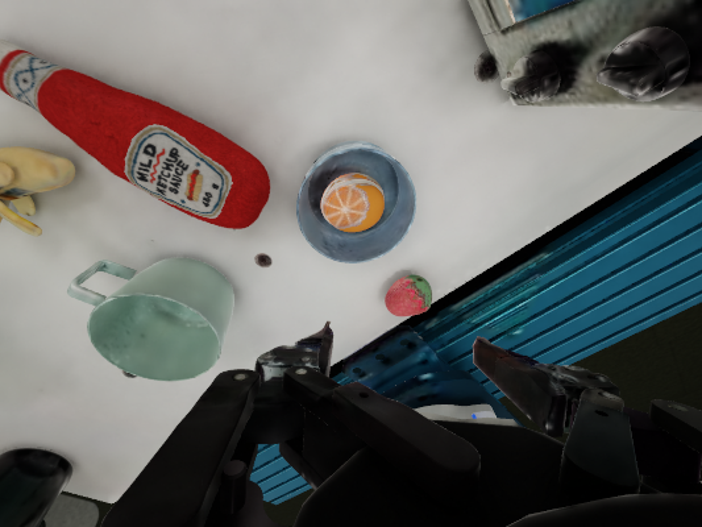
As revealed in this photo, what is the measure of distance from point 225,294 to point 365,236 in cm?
17.7

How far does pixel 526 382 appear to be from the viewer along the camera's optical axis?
12.6 cm

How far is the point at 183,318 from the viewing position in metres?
0.378

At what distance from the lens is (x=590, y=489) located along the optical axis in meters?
0.053

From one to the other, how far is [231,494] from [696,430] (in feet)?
0.393

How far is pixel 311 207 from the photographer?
312 millimetres

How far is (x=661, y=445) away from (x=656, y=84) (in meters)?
0.151

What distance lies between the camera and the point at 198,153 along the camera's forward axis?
221mm

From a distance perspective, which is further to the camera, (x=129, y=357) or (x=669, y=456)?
(x=129, y=357)

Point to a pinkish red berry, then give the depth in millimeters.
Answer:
(412, 302), 345 millimeters

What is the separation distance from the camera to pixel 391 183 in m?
0.309

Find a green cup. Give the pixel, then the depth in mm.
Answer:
(171, 339), 359 mm

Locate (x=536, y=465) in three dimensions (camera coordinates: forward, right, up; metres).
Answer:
(0.066, 0.041, -0.045)

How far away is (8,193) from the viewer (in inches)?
9.67

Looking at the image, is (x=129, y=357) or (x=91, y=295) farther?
(x=129, y=357)

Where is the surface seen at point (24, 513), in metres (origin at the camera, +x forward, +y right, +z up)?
(0.452, -0.541, -0.410)

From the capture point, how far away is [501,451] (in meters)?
0.070

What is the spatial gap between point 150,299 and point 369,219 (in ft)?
0.977

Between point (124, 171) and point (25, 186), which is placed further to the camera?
point (25, 186)

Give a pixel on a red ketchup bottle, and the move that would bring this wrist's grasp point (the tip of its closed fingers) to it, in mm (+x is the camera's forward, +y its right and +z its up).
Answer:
(157, 166), offset (23, -182, 124)

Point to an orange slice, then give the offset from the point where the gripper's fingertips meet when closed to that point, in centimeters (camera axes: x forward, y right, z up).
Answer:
(357, 210), offset (8.4, -2.6, 10.0)
